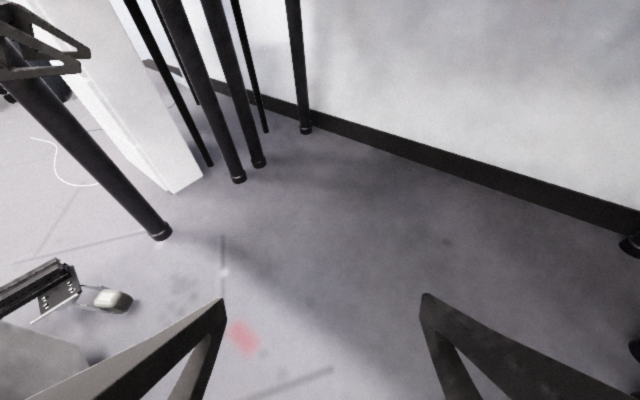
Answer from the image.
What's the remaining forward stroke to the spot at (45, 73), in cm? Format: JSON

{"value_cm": 23.3}

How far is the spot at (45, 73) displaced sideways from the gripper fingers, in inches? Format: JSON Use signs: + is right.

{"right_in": -13.6}

